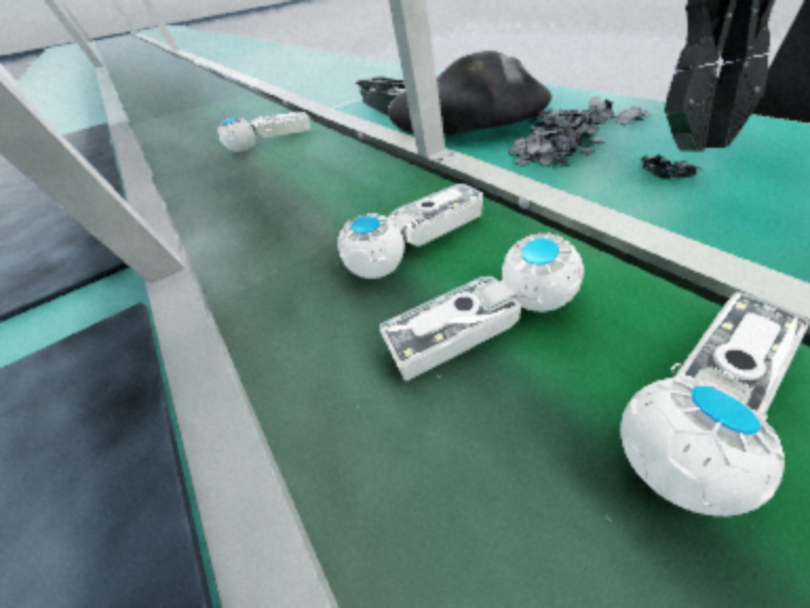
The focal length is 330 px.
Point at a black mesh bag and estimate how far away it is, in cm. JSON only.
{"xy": [469, 100], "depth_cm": 47.3}
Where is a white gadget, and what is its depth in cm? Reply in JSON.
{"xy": [374, 245], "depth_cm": 30.4}
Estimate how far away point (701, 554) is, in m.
0.166
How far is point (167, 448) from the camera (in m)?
0.214
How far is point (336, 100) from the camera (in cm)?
80.7
